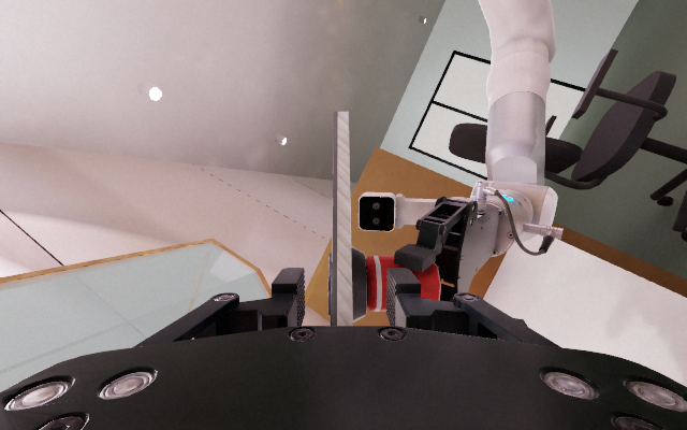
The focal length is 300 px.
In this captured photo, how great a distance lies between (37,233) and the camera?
84.9 centimetres

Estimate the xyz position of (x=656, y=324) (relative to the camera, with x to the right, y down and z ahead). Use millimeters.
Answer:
(271, 94, 257)

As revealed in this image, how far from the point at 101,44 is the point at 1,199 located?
0.930 metres

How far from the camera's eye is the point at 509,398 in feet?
0.122

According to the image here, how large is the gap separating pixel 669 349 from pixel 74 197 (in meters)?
1.550

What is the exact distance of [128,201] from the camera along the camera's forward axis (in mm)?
1254

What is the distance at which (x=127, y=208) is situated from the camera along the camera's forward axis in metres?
1.198

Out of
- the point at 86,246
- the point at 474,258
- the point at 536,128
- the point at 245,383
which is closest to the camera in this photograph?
the point at 245,383

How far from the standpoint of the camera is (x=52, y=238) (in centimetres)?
85.7

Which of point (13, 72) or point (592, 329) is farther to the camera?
point (13, 72)

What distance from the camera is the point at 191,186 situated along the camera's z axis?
174.7cm

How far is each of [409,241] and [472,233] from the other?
0.783 metres

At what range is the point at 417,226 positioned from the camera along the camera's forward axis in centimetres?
19.1

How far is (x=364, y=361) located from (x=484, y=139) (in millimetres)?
1566

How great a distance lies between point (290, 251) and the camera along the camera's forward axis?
57.26 inches

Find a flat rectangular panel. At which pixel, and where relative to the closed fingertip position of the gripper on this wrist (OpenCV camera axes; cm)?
[342, 167], offset (-0.1, -4.8, 1.5)

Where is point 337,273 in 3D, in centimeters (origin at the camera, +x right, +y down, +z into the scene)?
(-0.2, 2.0, 9.9)

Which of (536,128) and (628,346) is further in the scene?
(536,128)
